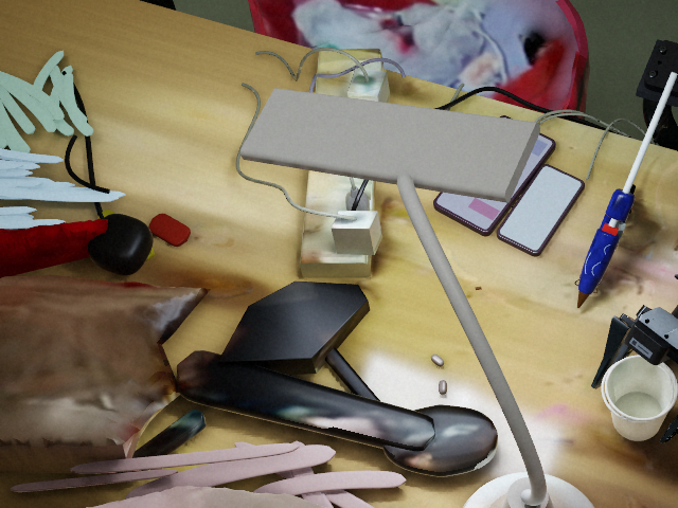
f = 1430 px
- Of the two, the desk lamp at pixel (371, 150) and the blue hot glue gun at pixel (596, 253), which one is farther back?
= blue hot glue gun
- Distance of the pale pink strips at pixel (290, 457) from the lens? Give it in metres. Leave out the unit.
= 1.51
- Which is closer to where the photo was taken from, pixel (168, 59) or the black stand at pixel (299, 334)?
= black stand at pixel (299, 334)
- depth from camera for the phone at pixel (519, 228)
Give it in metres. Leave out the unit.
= 1.63
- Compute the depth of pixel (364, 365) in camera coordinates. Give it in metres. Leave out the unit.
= 1.58
